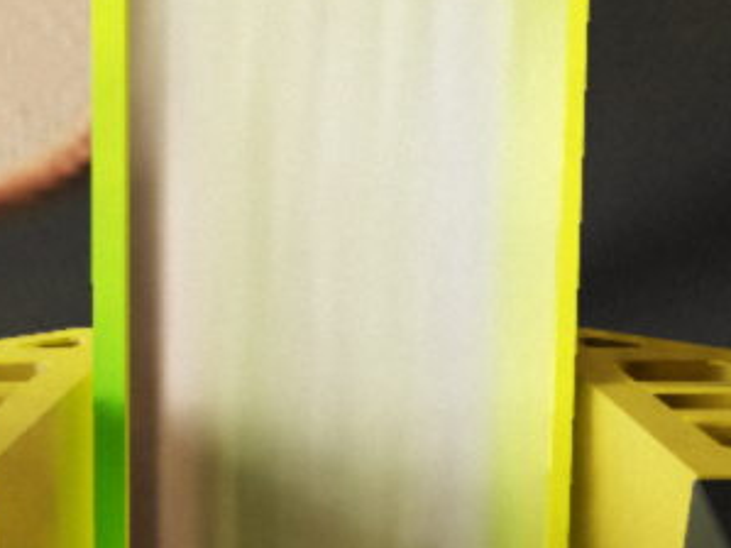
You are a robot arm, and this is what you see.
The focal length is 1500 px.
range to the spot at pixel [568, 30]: 4.6 in
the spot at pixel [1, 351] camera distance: 5.4 in
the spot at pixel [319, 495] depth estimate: 4.9 in
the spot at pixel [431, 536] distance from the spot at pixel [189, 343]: 1.0 in
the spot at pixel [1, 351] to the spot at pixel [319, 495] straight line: 1.3 in
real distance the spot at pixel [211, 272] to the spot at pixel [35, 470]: 0.9 in
